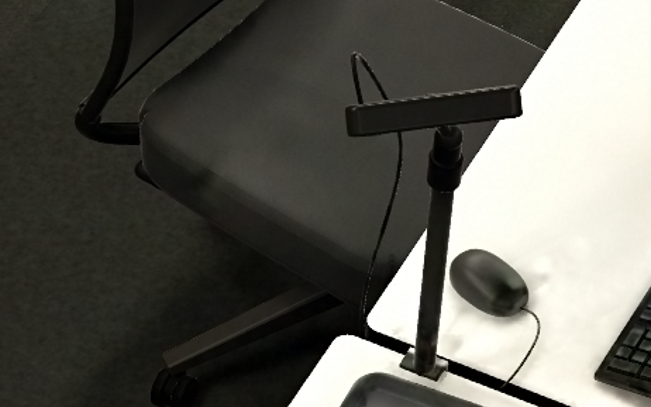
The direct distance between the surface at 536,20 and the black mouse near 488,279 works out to 1.49 m.
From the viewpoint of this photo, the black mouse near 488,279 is 2.85 m away.
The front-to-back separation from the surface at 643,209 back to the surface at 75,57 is 1.21 m.
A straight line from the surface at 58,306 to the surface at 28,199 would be 0.24 m long.
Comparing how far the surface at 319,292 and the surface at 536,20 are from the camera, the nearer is the surface at 319,292.
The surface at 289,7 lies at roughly 3.61 m from the camera.
